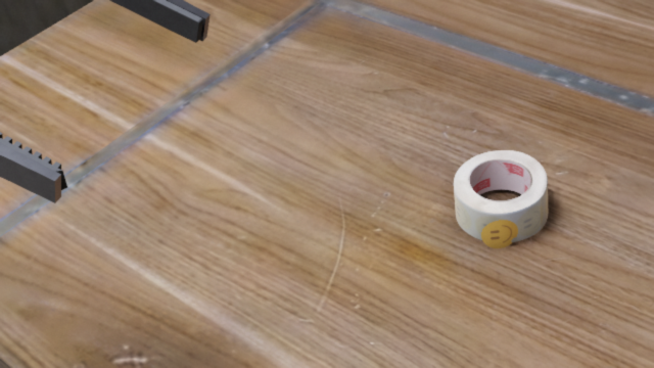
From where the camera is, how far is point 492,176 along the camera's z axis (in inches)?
28.47

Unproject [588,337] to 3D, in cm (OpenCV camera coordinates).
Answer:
(16.3, 9.6, 62.3)

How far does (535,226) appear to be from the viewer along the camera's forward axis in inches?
27.19

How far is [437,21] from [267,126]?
200mm

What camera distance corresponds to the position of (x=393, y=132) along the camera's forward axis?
2.633 ft

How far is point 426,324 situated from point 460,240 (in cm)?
7.9

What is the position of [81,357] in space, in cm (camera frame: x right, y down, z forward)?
(-16.5, 11.6, 66.9)

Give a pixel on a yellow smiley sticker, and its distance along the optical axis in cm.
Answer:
[505,233], 68.3 cm

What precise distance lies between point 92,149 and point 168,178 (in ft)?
0.282

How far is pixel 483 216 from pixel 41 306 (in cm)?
31.9

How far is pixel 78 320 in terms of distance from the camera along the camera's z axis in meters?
0.695

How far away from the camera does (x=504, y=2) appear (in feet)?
3.030

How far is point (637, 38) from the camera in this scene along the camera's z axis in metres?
0.853

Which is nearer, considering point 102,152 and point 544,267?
point 544,267

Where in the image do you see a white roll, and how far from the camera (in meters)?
(466,191), 0.694 meters

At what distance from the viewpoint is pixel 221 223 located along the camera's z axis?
74.9 centimetres

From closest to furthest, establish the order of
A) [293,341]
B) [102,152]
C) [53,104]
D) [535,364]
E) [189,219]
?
[535,364] < [293,341] < [189,219] < [102,152] < [53,104]

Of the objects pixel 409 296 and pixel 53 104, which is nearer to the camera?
pixel 409 296

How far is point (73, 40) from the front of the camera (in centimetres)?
97.9
